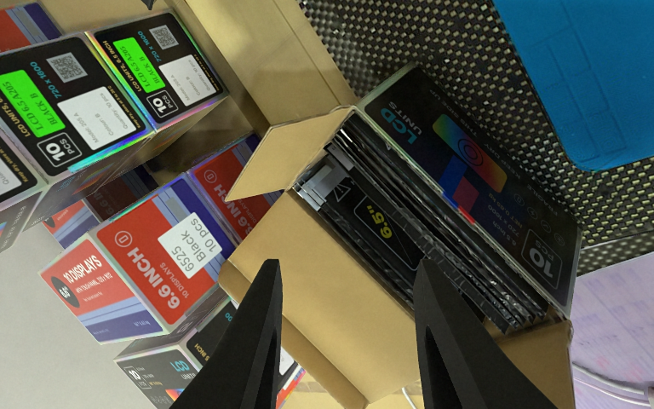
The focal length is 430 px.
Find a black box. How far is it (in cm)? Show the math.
Pixel: (66, 109)
Edge pixels: (12, 142), (139, 110)
Size in pixels = sqrt((139 - 12)^2 + (142 - 110)^2) = 131 px
True size ≈ 9.3 cm
Depth = focal length * true size / size in pixels = 430 * 9.3 / 131 = 30.5 cm
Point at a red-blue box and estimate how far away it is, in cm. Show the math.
Pixel: (155, 262)
Edge pixels: (107, 219), (186, 317)
Size in pixels = sqrt((186 - 107)^2 + (317 - 219)^2) = 126 px
True size ≈ 9.6 cm
Depth = focal length * true size / size in pixels = 430 * 9.6 / 126 = 32.8 cm
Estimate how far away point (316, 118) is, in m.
0.236
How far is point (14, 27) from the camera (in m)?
0.483
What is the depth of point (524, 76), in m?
0.280
